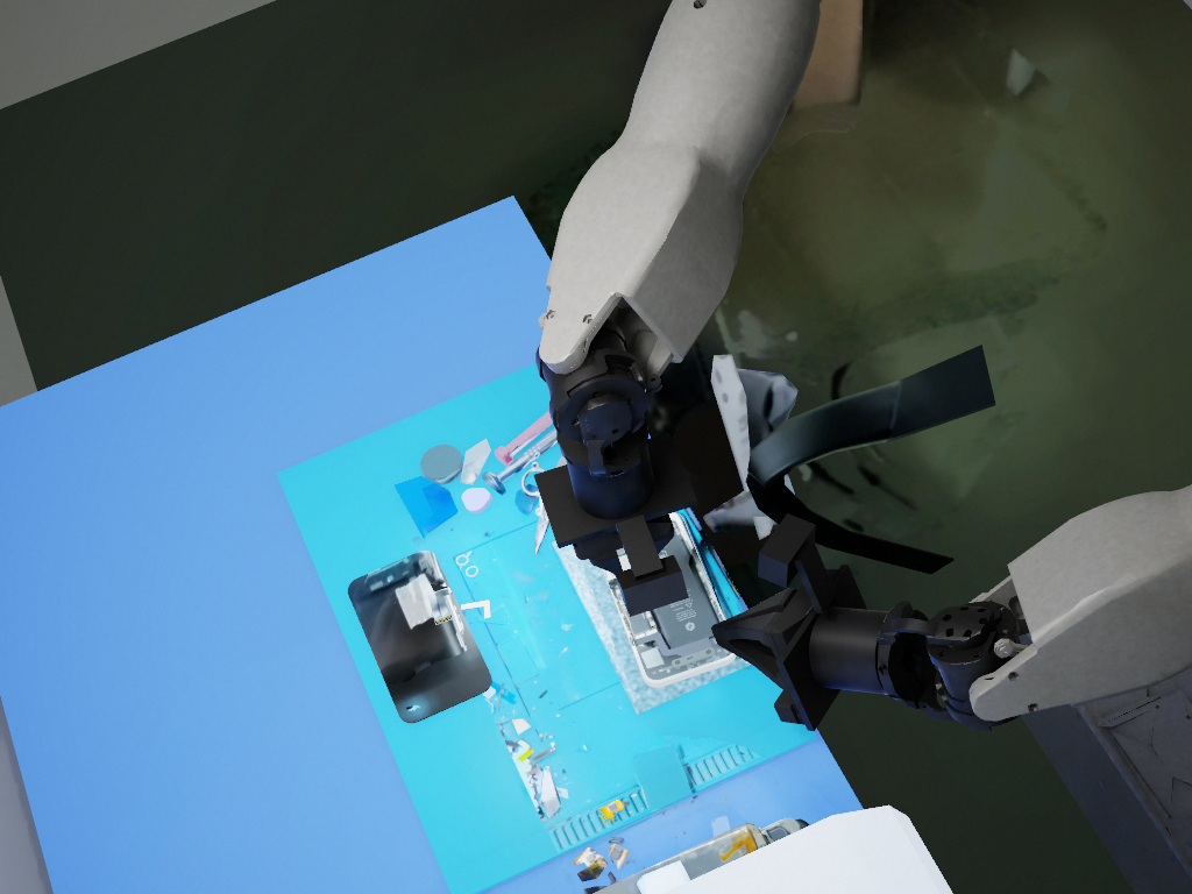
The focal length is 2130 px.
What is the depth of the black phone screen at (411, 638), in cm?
161.4
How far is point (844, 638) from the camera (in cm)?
145.9
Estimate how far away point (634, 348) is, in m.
1.456
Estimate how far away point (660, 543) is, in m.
1.511
